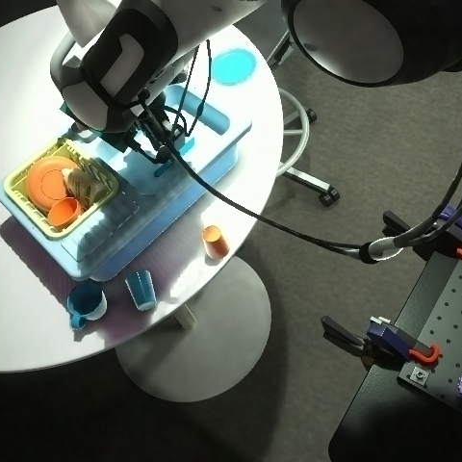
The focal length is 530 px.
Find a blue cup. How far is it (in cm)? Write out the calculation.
Location: (140, 288)
Endpoints: (135, 272), (150, 308)
Span in the image = sqrt((150 - 135)^2 + (308 - 272)^2) = 39 px
True span ≈ 6.2 cm
Depth = focal length * true span / span in the image = 530 * 6.2 / 39 = 84.3 cm
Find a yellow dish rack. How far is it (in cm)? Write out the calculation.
Location: (15, 176)
Endpoints: (28, 216), (91, 157)
Span in the image = sqrt((91 - 28)^2 + (216 - 157)^2) = 86 px
True span ≈ 14.1 cm
Depth = focal length * true span / span in the image = 530 * 14.1 / 86 = 86.9 cm
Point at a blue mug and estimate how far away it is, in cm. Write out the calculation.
Location: (79, 302)
Endpoints: (73, 288), (93, 319)
Span in the image = sqrt((93 - 73)^2 + (319 - 288)^2) = 37 px
True span ≈ 5.9 cm
Depth = focal length * true span / span in the image = 530 * 5.9 / 37 = 84.5 cm
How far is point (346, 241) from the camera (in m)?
2.041
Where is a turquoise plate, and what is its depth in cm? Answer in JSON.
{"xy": [238, 67], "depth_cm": 108.3}
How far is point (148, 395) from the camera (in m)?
1.883
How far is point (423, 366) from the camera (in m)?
0.762
